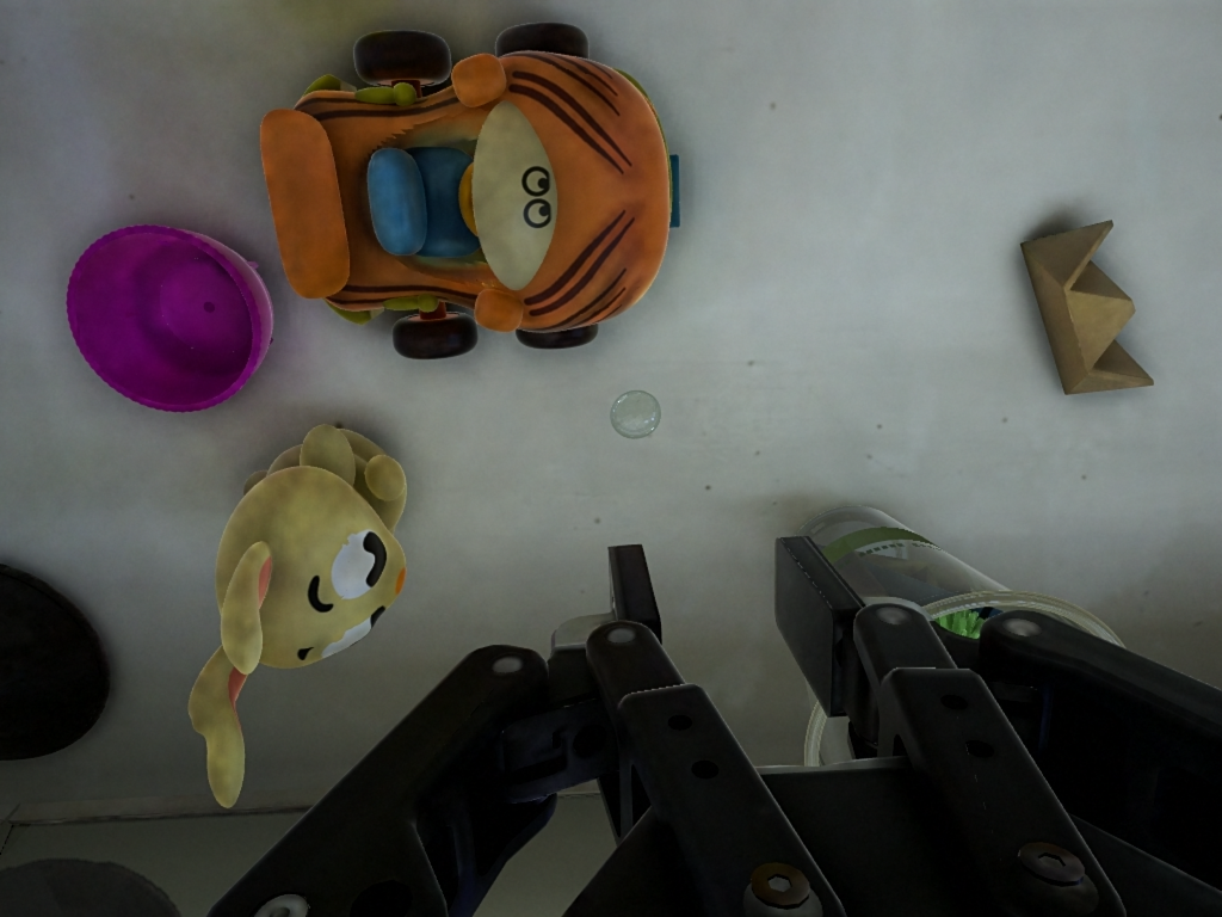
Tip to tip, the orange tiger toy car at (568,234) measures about 117mm.
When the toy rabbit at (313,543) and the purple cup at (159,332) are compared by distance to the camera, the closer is the toy rabbit.
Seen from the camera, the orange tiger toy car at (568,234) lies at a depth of 218mm.
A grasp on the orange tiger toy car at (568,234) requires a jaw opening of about 69mm.
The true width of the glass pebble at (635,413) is 19mm.
